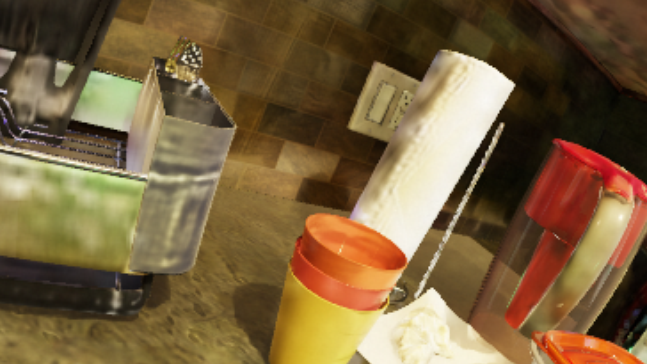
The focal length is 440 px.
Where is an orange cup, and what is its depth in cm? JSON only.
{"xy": [368, 263], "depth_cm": 34.2}
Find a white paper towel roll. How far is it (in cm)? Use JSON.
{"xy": [477, 87], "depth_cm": 41.5}
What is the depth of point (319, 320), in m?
0.28
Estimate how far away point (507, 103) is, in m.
0.83
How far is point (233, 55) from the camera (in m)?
0.53
